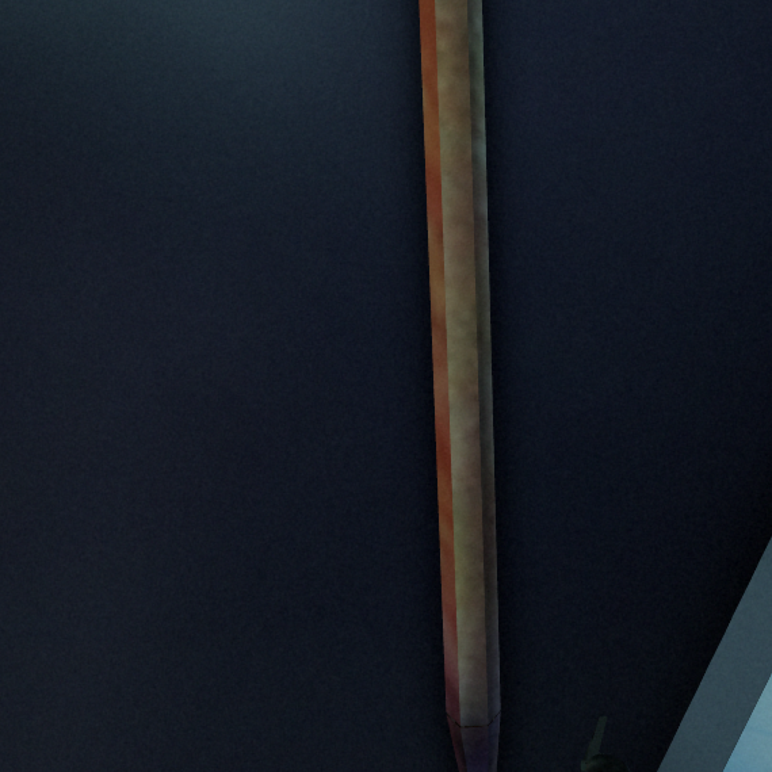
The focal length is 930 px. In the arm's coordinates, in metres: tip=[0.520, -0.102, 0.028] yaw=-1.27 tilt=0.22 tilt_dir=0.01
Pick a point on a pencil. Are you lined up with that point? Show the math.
Pencil: at (467, 347)
Spot straight below the gripper: (454, 587)
Error right in the picture ≈ 0.003 m
Error up in the picture ≈ 0.035 m
Picture right, in the arm's axes = (cos(yaw), sin(yaw)) = (cos(-1.27), sin(-1.27)) = (0.296, -0.955)
Picture up, in the arm's axes = (-sin(yaw), cos(yaw)) = (0.955, 0.296)
Move = error right × picture right + error up × picture up = 0.003 × (0.296, -0.955) + 0.035 × (0.955, 0.296) = (0.034, 0.007) m
Goal = tip + move = (0.520, -0.102) + (0.034, 0.007) = (0.554, -0.095) m
Distance to move = √(0.034² + 0.007²) = 0.035 m
Lined up (within 0.02 m)? 0.035 ≥ 0.02, so no
